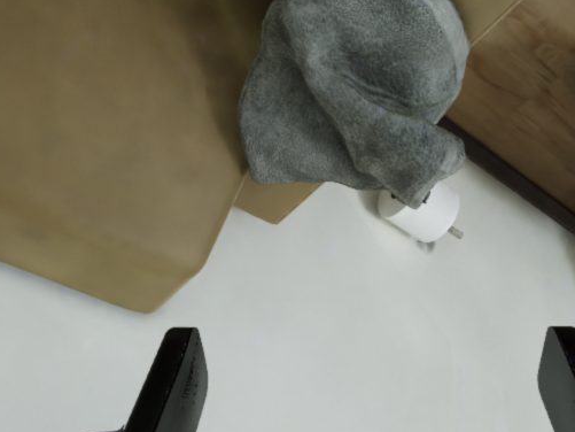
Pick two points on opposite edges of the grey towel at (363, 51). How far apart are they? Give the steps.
Actual size ≈ 19.7 cm
Opposite edges: (261, 34), (464, 68)
Size in the image = sqrt((464 - 261)^2 + (68 - 34)^2) = 206 px
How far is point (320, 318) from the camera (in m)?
0.730
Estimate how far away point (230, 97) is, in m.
0.560
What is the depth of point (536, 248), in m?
1.331
